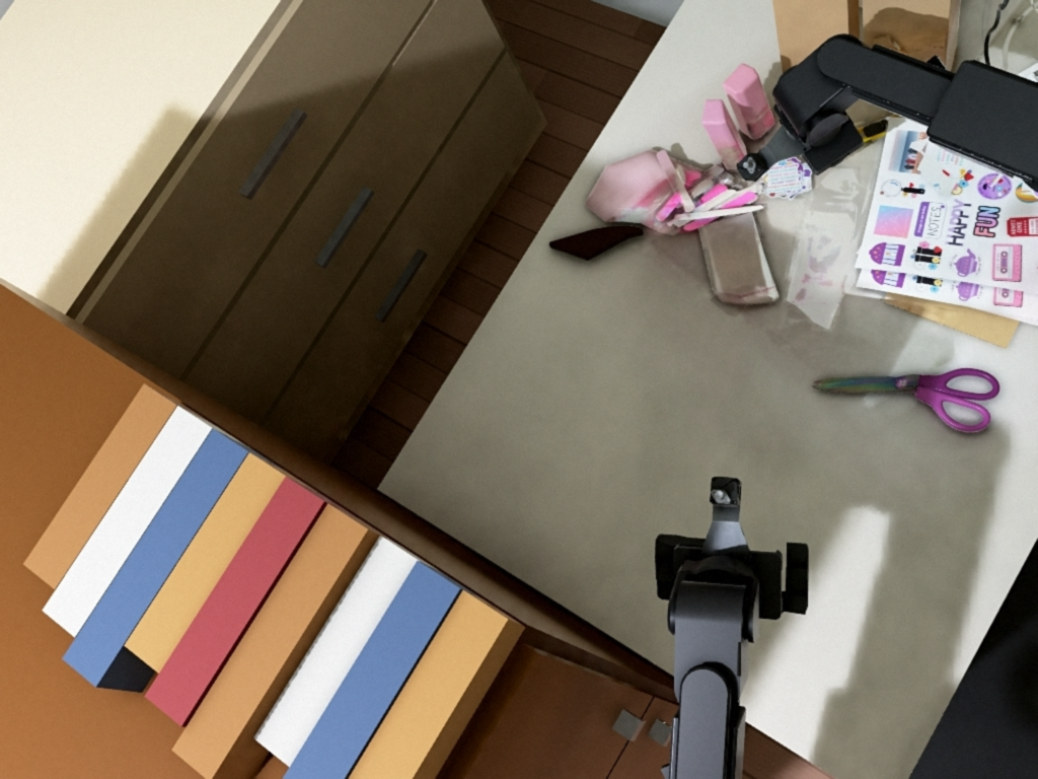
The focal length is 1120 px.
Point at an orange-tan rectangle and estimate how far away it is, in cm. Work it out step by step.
Pixel: (125, 442)
Endpoints: (27, 566), (177, 401)
Size in the image = sqrt((177 - 27)^2 + (566 - 401)^2) = 223 px
Real size ≈ 19.4 cm
Distance from the camera = focal length * real size / size in the image = 1120 * 19.4 / 223 = 97.4 cm
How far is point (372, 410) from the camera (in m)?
2.323
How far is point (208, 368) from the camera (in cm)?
183.8
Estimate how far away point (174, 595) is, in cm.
92.5
